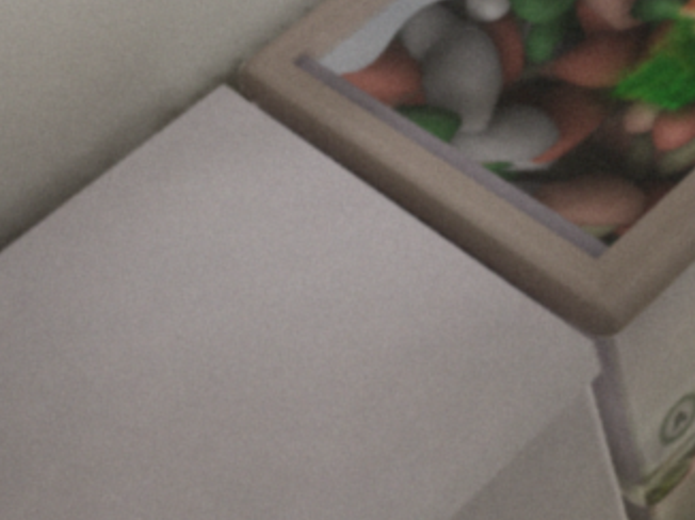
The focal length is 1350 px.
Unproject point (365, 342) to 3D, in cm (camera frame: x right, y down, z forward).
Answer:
(2.2, 9.9, 164.6)

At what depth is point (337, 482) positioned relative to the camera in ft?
5.027

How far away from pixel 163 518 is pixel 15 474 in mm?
218

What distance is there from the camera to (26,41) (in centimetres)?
190.3

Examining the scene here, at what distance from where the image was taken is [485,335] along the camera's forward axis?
1600 mm

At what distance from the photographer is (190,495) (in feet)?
5.183

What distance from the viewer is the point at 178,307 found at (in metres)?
1.770

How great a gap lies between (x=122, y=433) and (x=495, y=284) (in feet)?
1.591

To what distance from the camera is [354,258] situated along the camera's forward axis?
1.736m

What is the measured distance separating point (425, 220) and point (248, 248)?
238 mm

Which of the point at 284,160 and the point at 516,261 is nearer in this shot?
the point at 516,261

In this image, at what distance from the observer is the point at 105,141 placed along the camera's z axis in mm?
2074

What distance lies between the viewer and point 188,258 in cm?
182.1

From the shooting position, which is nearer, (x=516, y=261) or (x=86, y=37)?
(x=516, y=261)

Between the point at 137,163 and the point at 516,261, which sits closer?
the point at 516,261

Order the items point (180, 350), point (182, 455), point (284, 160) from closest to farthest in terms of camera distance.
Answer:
point (182, 455) < point (180, 350) < point (284, 160)

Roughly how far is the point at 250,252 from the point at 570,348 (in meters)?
0.469

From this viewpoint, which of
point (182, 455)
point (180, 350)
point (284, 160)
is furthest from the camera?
point (284, 160)

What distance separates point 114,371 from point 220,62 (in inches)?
24.16

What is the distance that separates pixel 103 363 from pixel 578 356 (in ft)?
1.997

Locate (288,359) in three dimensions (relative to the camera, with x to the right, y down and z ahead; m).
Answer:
(-0.071, 0.120, 1.664)

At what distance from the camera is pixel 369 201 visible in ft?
5.884

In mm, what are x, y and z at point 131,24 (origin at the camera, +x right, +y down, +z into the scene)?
(-319, -348, 1997)
